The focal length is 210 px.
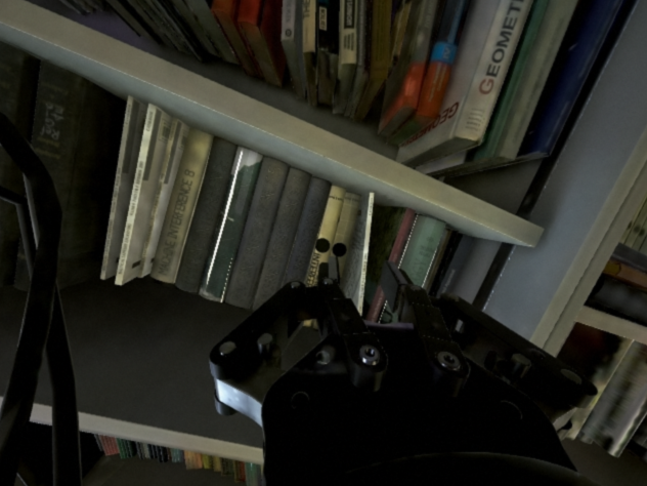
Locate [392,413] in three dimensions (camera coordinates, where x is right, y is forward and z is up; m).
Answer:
(0.019, 0.059, -0.048)

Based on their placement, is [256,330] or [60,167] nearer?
[256,330]

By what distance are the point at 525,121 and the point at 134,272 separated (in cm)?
58.3

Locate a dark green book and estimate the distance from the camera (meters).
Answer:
(225,249), 0.346 meters

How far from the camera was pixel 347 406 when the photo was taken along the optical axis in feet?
0.20

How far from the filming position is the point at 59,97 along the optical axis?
24.6 centimetres

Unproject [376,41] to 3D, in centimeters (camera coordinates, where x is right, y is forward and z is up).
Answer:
(7.6, 30.9, 29.4)

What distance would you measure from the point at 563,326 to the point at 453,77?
1.190 ft

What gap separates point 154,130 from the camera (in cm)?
27.3

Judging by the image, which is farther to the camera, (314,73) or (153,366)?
(314,73)

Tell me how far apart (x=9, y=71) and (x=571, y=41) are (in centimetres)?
66.7

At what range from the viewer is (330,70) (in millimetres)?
351

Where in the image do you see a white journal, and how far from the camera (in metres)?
(161, 126), 0.285 metres

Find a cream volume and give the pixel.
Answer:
(184,196)

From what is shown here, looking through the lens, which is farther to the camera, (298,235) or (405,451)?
(298,235)

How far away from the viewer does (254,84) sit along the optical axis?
463 mm

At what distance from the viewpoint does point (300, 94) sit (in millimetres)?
452

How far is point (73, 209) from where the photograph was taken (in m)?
0.28

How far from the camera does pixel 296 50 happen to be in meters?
0.33
